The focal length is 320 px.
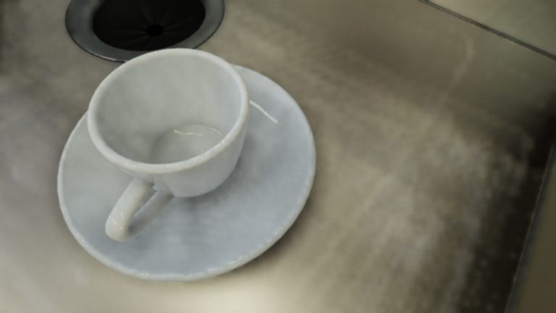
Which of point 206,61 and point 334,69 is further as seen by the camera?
point 334,69

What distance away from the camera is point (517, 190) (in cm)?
17.2

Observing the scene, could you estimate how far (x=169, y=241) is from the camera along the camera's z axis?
0.142m

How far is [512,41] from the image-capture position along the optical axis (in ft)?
0.766

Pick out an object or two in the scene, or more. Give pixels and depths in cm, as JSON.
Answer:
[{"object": "white espresso cup", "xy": [153, 103], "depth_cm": 15.6}]

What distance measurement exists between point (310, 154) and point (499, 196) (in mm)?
106

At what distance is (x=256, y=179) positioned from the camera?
0.164 m

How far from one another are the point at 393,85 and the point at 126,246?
18.0 centimetres

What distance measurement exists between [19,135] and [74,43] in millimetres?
78

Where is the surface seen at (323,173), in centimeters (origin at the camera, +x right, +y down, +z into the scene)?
(2.5, 0.9, 17.3)

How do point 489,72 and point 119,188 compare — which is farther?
point 489,72

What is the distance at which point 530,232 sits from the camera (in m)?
0.160

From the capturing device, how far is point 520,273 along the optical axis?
149 mm

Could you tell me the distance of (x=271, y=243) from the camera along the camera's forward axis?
0.433 ft

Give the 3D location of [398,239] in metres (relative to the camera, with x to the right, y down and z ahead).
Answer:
(0.059, 0.041, 0.156)

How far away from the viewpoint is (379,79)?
0.210 m

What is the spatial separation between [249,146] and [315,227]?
56 millimetres
